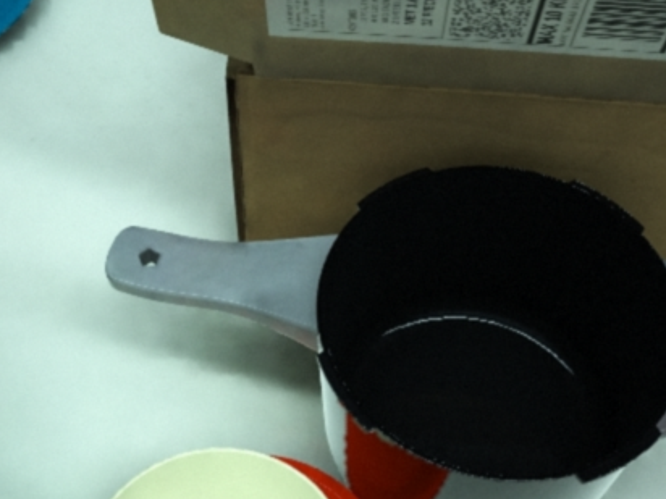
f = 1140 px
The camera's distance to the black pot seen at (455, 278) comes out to 17.0 inches.
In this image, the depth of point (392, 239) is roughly 15.7 inches.
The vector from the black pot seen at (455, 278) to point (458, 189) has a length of 2.1 inches.
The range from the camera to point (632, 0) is 12.2 inches.
